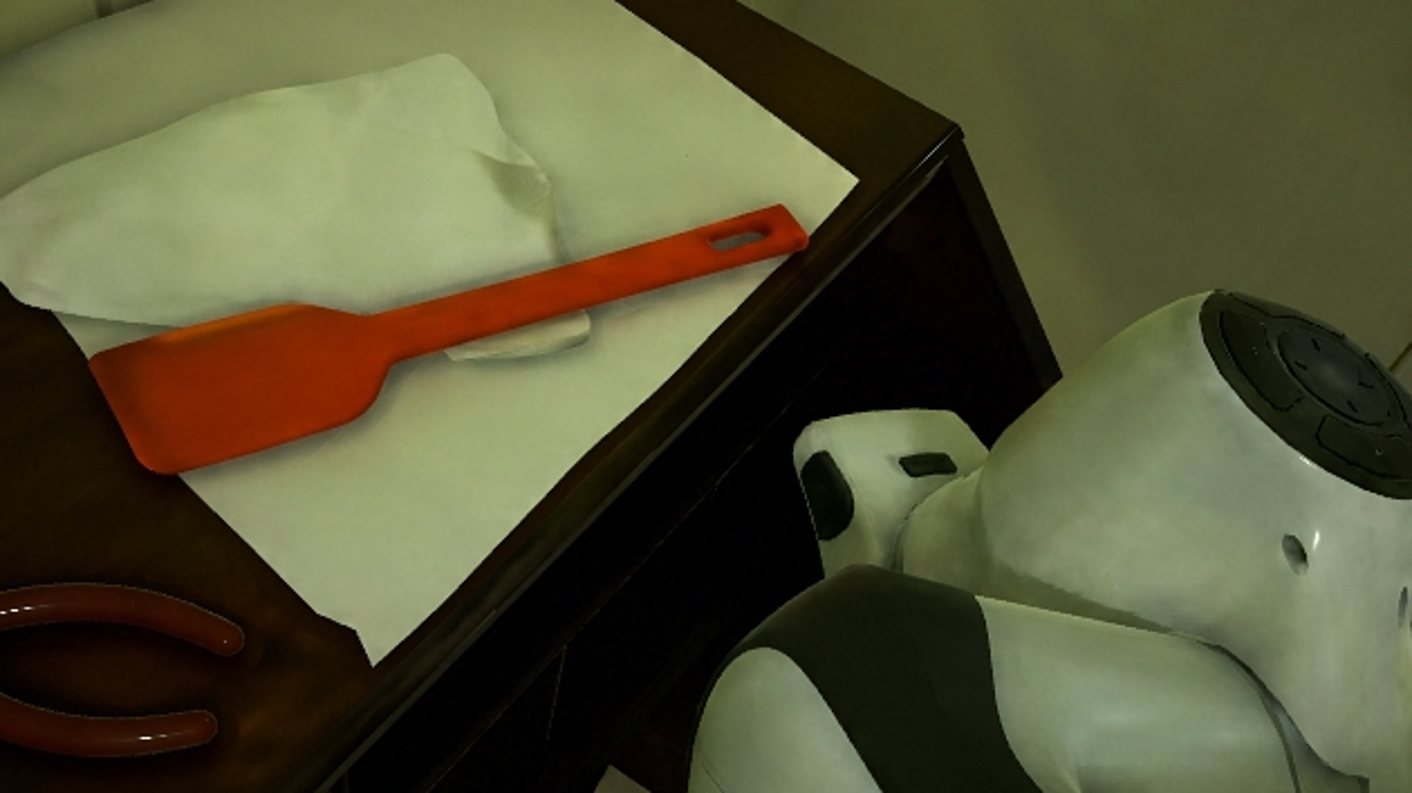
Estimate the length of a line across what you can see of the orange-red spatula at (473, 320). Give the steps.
Actual span ≈ 25.5 cm
Edges: (116, 418), (804, 231)
Span in pixels = √((804 − 116)² + (418 − 231)²) = 713 px
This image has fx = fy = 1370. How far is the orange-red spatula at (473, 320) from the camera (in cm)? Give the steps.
Depth = focal length × actual span / span in pixels = 1370 × 25.5 / 713 = 49.0 cm
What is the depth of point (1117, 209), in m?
1.114
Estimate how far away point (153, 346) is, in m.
0.441
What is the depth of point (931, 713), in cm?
25.7
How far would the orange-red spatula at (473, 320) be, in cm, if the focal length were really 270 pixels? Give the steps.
Depth = focal length × actual span / span in pixels = 270 × 25.5 / 713 = 9.7 cm
